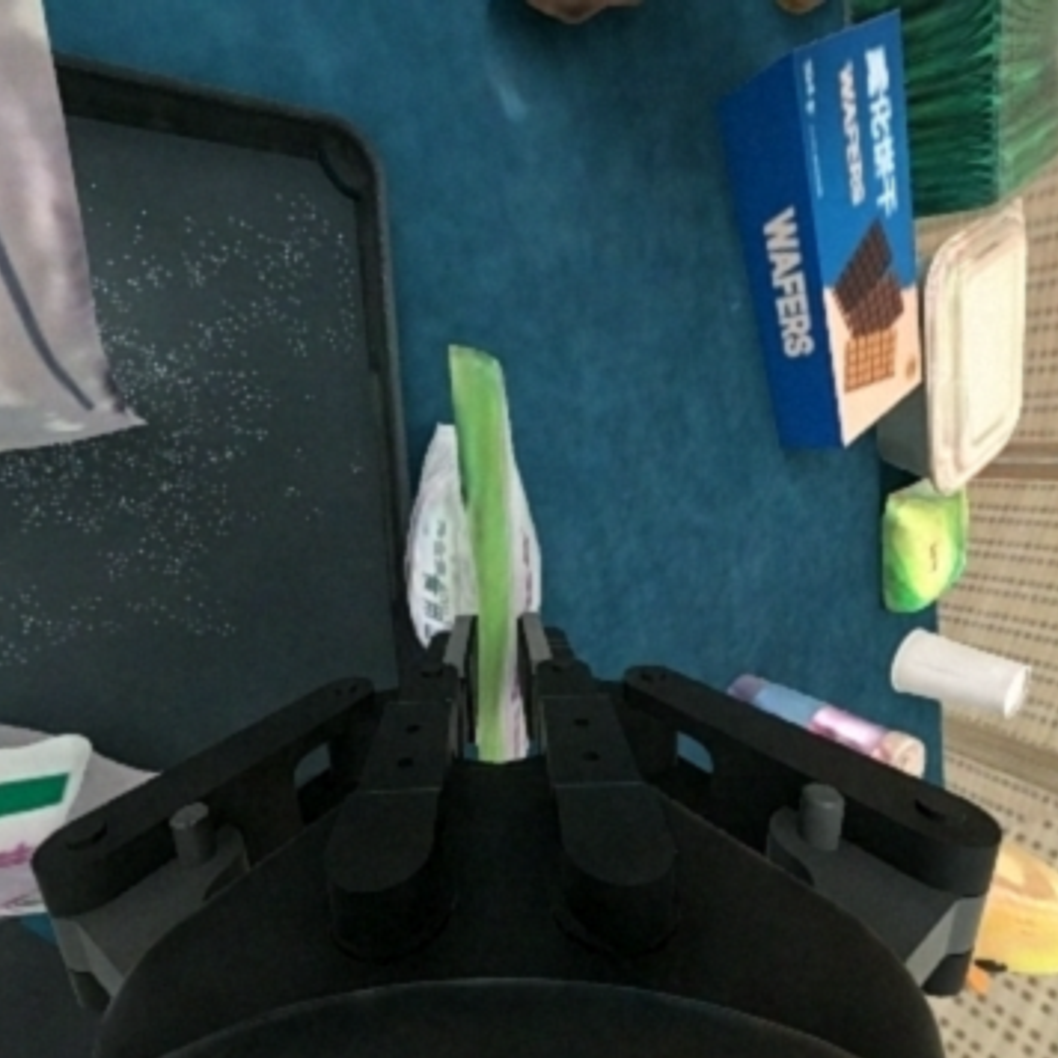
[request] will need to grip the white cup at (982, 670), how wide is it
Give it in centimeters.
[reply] Width-wise, the white cup at (982, 670) comes in at 5.8 cm.
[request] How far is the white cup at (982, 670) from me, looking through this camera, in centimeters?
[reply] In camera coordinates, the white cup at (982, 670) has a depth of 47.8 cm.
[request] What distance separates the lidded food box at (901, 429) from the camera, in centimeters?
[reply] In camera coordinates, the lidded food box at (901, 429) has a depth of 40.1 cm.
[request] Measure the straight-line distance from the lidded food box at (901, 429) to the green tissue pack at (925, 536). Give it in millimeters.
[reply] Measured point to point, the lidded food box at (901, 429) and the green tissue pack at (925, 536) are 98 mm apart.
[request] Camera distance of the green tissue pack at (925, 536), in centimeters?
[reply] In this image, the depth of the green tissue pack at (925, 536) is roughly 42.8 cm.
